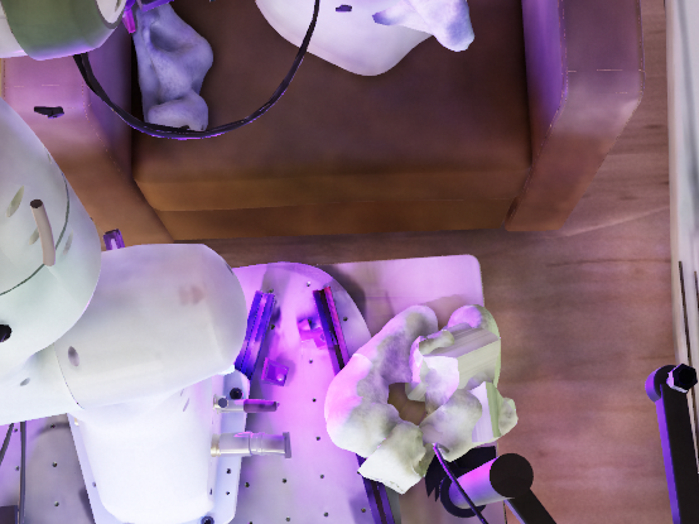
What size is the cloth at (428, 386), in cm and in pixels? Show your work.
True size: about 20.0 cm
Opposite edges: (334, 441), (500, 345)
Apparent size = sqrt((500 - 334)^2 + (441 - 345)^2) = 192 px
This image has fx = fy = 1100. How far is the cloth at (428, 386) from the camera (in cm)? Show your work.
Distance = focal length * true size / apparent size = 1100 * 20.0 / 192 = 114.6 cm
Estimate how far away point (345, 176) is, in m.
1.559
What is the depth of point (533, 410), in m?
1.943
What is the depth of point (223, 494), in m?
1.107
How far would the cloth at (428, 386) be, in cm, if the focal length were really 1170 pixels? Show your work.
Distance = focal length * true size / apparent size = 1170 * 20.0 / 192 = 121.9 cm
